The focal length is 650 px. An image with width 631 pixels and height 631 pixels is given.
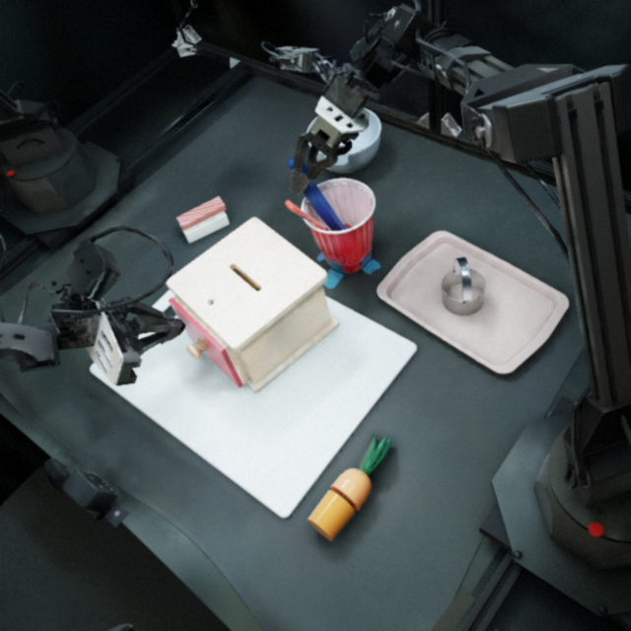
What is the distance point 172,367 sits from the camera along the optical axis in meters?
0.875

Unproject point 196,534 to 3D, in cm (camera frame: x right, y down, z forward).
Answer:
(-13.6, 25.2, 74.1)

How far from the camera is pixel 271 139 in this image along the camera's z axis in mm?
1129

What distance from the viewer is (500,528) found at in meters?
0.664

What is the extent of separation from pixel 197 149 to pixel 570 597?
0.895 meters

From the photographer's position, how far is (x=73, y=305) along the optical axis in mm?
704

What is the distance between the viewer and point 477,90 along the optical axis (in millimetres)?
539

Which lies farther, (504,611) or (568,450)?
(504,611)

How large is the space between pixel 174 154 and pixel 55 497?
605mm

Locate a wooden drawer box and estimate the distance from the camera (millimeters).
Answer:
(277, 309), 766 millimeters

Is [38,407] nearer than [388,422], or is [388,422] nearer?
[388,422]

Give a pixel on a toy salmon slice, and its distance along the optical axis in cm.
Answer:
[217, 205], 100.5 cm

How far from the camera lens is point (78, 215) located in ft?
3.428

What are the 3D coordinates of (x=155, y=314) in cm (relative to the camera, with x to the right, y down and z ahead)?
(-19.7, -0.2, 79.5)

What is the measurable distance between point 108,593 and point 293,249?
1.750 ft

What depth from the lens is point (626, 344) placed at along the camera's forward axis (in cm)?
51.7

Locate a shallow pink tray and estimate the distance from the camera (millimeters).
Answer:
(526, 304), 848 millimeters

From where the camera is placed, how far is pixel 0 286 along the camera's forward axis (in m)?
1.026

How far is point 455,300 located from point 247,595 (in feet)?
1.411

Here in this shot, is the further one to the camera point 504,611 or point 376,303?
point 376,303
